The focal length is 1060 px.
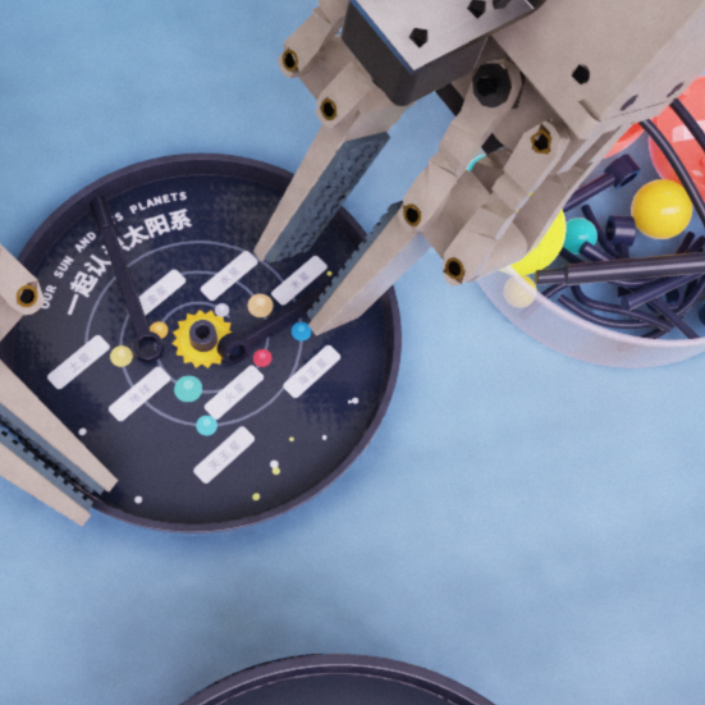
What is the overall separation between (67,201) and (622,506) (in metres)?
0.207

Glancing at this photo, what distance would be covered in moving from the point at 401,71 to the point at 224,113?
0.168 metres

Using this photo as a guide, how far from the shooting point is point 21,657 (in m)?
0.316

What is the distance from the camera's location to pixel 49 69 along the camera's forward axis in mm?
379

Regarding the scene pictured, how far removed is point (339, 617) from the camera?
0.326 meters

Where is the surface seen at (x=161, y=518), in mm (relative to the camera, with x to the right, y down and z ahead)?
(-58, 51, 327)

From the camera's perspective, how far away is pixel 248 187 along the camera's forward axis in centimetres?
36.5

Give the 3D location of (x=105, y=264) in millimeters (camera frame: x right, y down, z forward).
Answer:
(-81, -29, 352)

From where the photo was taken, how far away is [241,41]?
0.389 metres

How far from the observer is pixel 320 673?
0.824 feet

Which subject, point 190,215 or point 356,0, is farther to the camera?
point 190,215

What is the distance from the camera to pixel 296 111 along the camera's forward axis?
381 millimetres

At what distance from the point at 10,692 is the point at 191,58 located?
0.221 m

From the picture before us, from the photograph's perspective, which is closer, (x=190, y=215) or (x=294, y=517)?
(x=294, y=517)

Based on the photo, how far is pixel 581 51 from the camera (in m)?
0.225

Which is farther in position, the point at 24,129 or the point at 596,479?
the point at 24,129

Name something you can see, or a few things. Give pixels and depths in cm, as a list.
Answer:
- black rod [649, 266]: 34.9 cm
- yellow planet ball [659, 201]: 35.5 cm

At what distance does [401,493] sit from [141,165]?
139 mm
